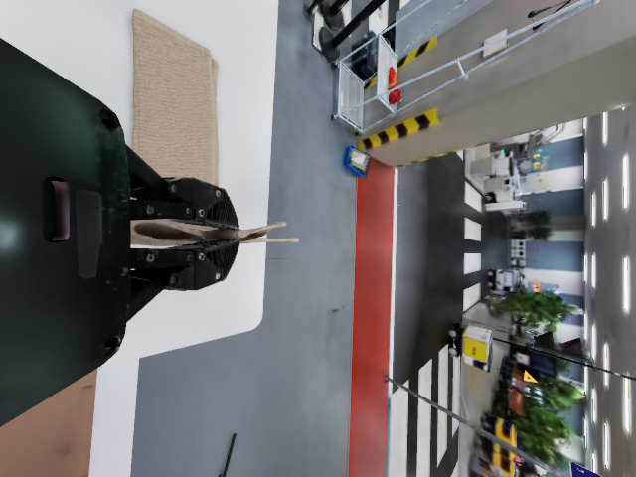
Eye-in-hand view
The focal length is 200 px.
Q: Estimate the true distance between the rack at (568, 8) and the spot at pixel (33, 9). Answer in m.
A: 1.993
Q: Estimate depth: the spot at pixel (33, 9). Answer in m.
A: 0.354
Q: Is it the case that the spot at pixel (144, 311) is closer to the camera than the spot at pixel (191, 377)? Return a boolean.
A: True
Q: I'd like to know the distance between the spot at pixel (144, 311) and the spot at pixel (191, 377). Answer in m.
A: 1.038
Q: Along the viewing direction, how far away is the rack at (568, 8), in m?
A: 1.009
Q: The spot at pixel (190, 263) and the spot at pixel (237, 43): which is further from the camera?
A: spot at pixel (237, 43)
